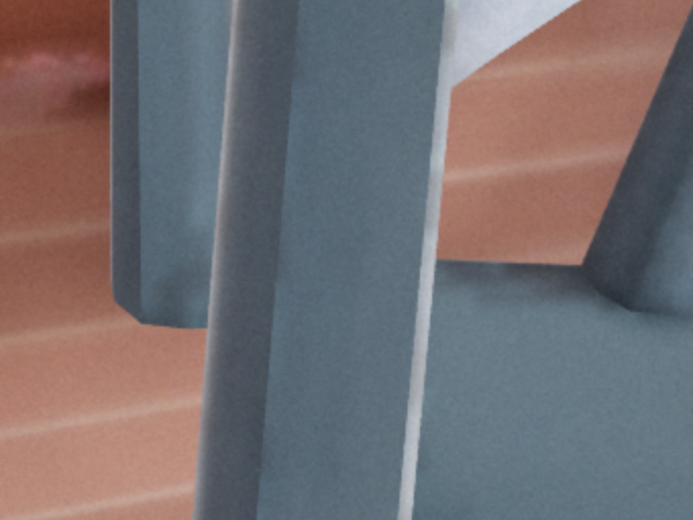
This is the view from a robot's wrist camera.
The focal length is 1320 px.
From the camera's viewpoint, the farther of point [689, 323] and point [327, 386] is point [689, 323].
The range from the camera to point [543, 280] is 50 centimeters.
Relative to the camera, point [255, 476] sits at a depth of 23 centimeters.
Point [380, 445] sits 23 centimeters from the camera.
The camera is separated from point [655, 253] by 49 centimeters.
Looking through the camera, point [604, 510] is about 39 centimeters away.
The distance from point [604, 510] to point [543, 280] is 13 centimeters.
